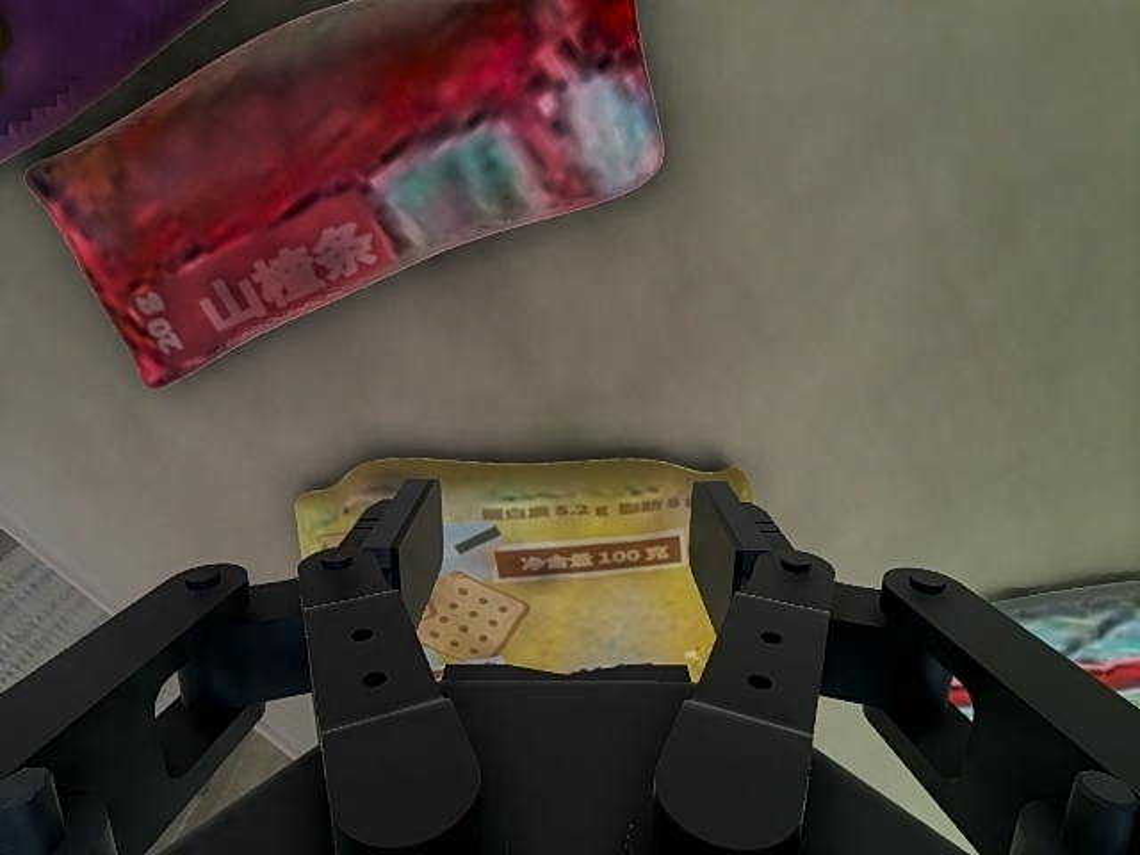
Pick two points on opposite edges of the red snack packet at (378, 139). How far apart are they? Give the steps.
Real size ≈ 15.7 cm
Endpoints: (80, 265), (639, 31)
Size in pixels = √((639 - 80)² + (265 - 31)²) = 606 px
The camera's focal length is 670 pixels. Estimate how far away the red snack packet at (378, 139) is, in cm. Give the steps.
Distance = focal length × real size / size in pixels = 670 × 15.7 / 606 = 17.4 cm
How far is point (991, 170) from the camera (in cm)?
18.0
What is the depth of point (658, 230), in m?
0.19
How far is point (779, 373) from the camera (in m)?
0.21
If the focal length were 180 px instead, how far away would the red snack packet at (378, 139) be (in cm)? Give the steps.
Distance = focal length × real size / size in pixels = 180 × 15.7 / 606 = 4.7 cm
